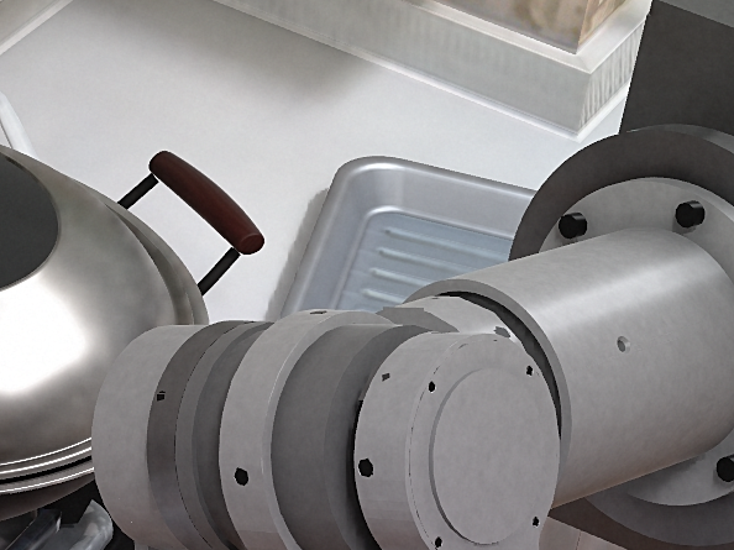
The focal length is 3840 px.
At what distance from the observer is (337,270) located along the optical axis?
274.5 centimetres

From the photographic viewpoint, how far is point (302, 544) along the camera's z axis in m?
1.33

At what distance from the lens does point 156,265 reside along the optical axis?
7.845 feet

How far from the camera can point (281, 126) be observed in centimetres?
291.6

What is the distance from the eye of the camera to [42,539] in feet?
7.88

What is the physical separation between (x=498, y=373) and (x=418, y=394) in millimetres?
40

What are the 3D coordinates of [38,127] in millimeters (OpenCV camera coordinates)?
(-244, -110, 2854)

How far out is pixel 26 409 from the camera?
7.210 ft

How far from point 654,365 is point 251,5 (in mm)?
1659

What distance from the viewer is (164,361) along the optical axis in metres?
1.38

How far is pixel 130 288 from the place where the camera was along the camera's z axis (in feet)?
7.53

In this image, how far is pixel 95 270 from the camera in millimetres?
2282

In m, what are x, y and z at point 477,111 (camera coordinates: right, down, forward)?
(0.086, -0.127, 2.985)

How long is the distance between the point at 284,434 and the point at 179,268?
108.1 centimetres

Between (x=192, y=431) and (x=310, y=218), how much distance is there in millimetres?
1468

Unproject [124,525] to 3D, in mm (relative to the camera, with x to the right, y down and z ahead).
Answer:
(-88, 91, 1392)

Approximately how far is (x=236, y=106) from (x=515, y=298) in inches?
60.75
